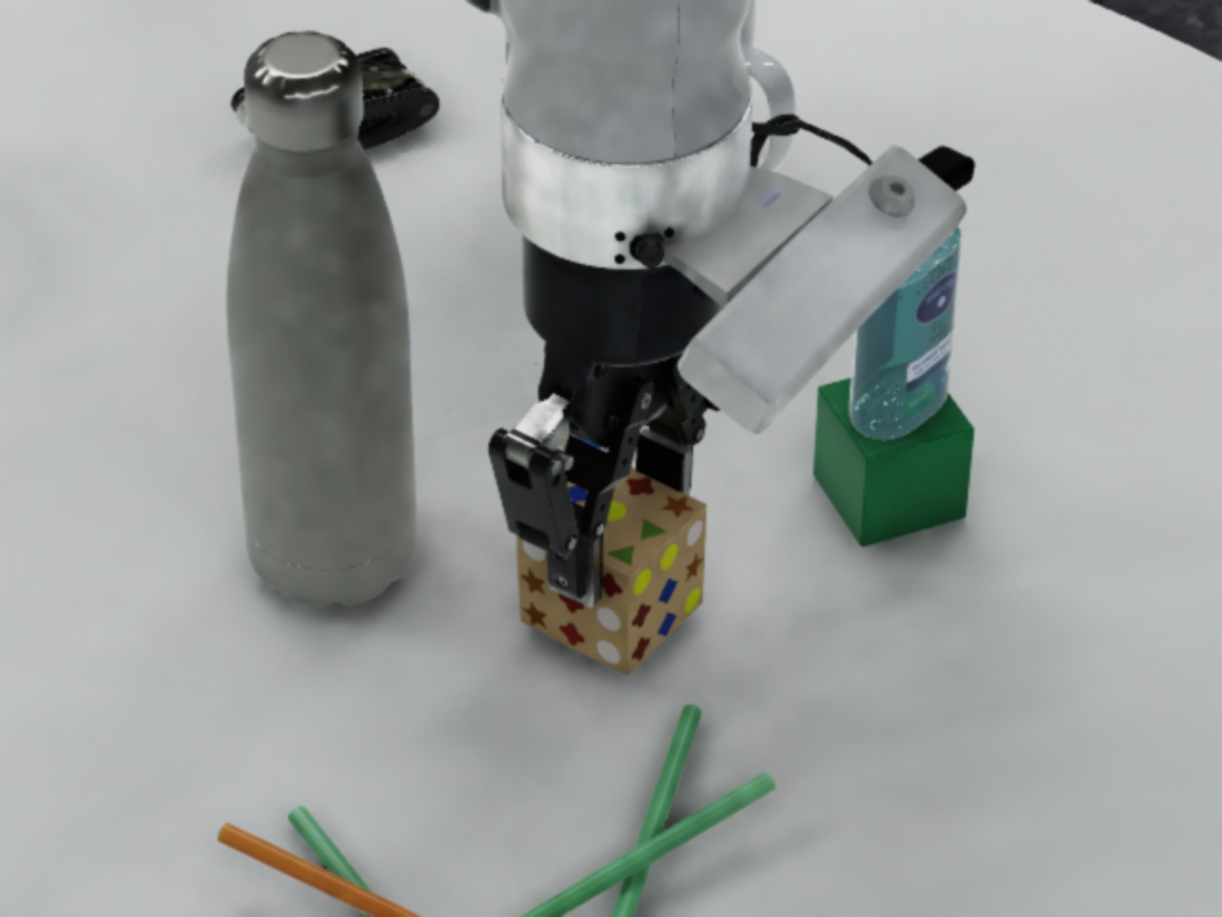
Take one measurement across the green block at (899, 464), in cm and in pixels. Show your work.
Real size ≈ 6.9 cm
Edge pixels: (813, 459), (971, 469)
Size in pixels = √((971 - 813)² + (469 - 459)²) = 158 px
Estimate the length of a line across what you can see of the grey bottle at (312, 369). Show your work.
Real size ≈ 6.9 cm
Edge pixels: (231, 375), (410, 362)
Size in pixels = √((410 - 231)² + (375 - 362)²) = 179 px
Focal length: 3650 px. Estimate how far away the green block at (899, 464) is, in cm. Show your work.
Distance from the camera = focal length · real size / size in pixels = 3650 · 6.9 / 158 = 159.4 cm
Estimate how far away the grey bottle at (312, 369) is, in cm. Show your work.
Distance from the camera = focal length · real size / size in pixels = 3650 · 6.9 / 179 = 140.7 cm
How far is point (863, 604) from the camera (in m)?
1.477
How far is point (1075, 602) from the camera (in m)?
1.478
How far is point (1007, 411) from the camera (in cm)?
156.5
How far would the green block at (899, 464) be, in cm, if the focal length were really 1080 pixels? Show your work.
Distance from the camera = focal length · real size / size in pixels = 1080 · 6.9 / 158 = 47.2 cm
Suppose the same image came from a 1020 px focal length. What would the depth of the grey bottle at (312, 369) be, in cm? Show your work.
Distance from the camera = focal length · real size / size in pixels = 1020 · 6.9 / 179 = 39.3 cm
